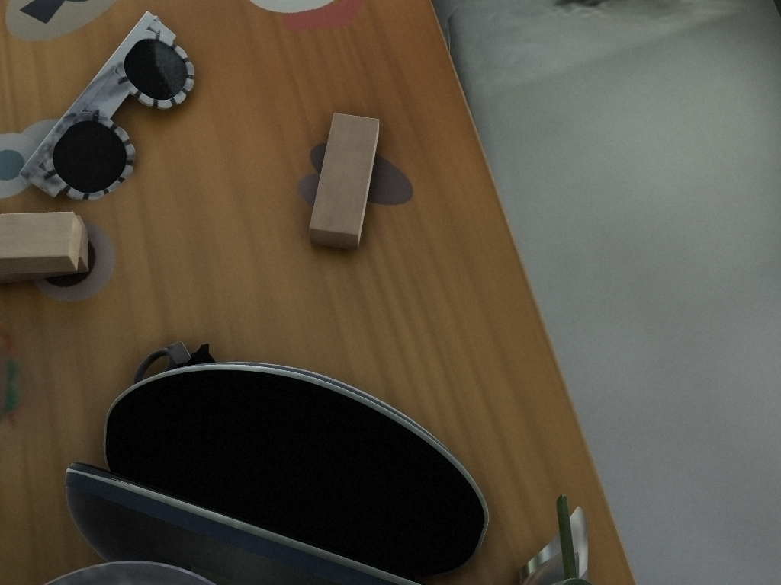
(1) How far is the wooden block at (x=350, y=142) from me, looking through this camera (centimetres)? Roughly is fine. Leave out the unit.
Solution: 46
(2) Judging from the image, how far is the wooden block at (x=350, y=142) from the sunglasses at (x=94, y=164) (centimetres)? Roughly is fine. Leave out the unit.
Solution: 13
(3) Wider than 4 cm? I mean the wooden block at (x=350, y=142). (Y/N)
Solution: N.
